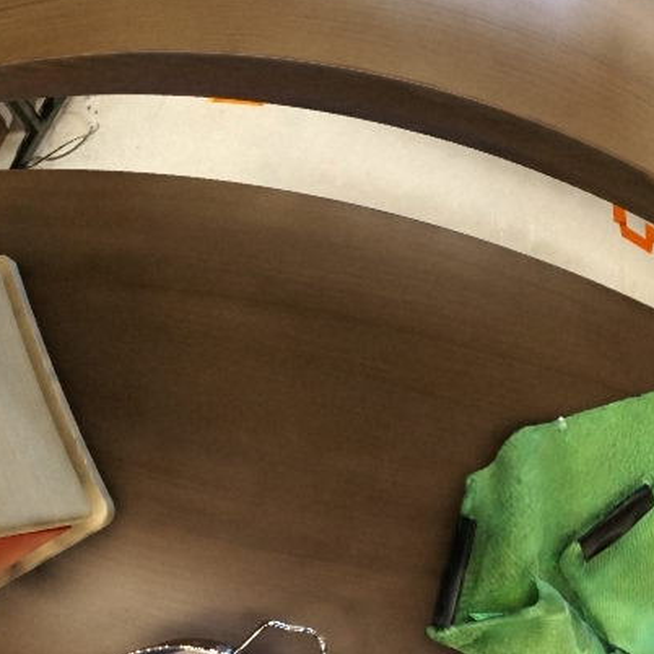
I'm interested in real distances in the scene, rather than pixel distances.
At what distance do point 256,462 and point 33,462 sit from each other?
0.090 m

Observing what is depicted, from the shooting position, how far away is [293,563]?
17.7 centimetres

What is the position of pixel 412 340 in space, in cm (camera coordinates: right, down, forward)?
(3.8, 0.5, 21.2)

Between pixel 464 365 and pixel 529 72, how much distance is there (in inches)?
5.37

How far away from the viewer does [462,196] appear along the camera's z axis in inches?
42.83

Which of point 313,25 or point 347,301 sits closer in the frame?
point 313,25

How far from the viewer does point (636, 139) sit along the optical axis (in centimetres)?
9.6

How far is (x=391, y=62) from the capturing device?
9.5 centimetres

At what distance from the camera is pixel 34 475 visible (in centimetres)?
14.1

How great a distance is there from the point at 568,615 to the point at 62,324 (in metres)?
0.251

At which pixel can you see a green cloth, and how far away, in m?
[620,573], 0.173 m

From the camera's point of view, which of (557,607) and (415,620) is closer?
(557,607)

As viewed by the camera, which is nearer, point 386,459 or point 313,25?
point 313,25

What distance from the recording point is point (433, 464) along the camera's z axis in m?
0.194

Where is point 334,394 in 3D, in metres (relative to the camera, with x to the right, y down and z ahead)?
(0.003, 0.028, 0.202)

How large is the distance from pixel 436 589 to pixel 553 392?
10.5 centimetres

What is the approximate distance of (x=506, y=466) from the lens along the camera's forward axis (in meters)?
0.186

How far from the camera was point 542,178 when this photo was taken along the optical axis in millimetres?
1135
